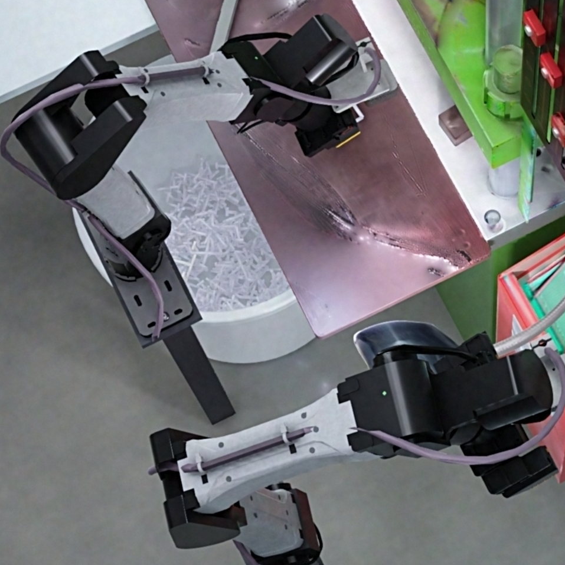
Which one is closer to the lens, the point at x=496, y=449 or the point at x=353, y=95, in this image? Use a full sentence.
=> When the point at x=496, y=449 and the point at x=353, y=95 are compared by distance to the camera, the closer is the point at x=496, y=449.
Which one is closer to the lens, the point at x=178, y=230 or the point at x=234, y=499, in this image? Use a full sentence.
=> When the point at x=178, y=230 and the point at x=234, y=499 are compared by distance to the camera, the closer is the point at x=234, y=499.
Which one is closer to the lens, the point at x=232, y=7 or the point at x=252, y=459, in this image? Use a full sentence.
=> When the point at x=232, y=7 and the point at x=252, y=459 are compared by distance to the camera, the closer is the point at x=252, y=459.
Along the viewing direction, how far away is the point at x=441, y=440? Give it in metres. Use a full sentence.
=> The camera depth at the point at x=441, y=440 is 1.63m.
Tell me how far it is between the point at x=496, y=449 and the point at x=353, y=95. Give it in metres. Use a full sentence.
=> The 3D distance between the point at x=496, y=449 and the point at x=353, y=95 comes to 0.56m.
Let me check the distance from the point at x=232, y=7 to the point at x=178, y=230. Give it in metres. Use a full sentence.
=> From the point at x=232, y=7 to the point at x=178, y=230 it is 0.71m.
